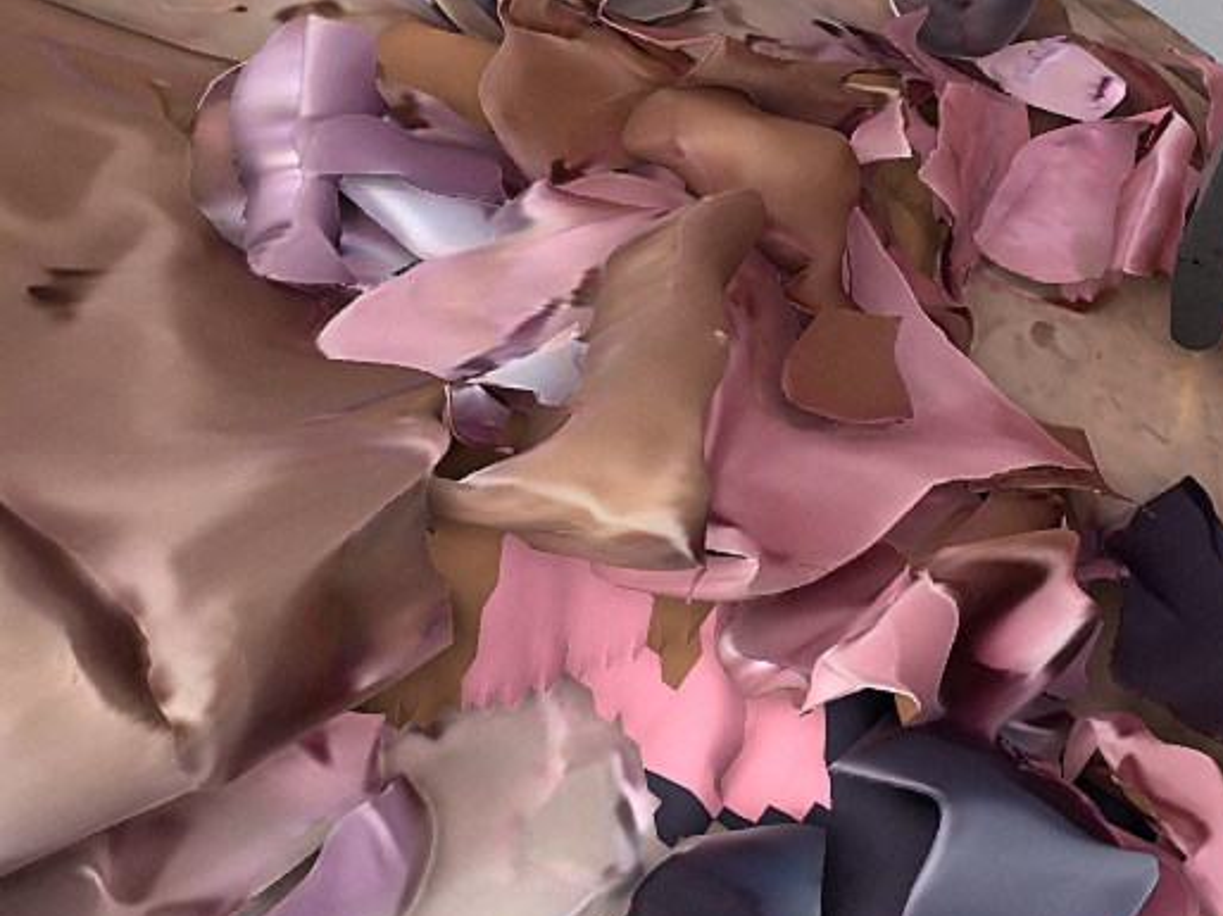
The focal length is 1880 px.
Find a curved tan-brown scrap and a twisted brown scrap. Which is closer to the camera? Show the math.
Curved tan-brown scrap: pixel (624, 410), depth ≈ 69.6 cm
Twisted brown scrap: pixel (767, 148), depth ≈ 84.0 cm
Compare the depths: 69.6 < 84.0
Closer: curved tan-brown scrap
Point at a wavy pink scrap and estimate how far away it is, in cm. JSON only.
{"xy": [1174, 779], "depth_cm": 76.8}
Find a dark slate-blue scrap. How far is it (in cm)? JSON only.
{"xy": [1055, 879], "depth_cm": 69.1}
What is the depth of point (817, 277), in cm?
84.8
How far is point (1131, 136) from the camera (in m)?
1.011
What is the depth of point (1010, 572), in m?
0.759
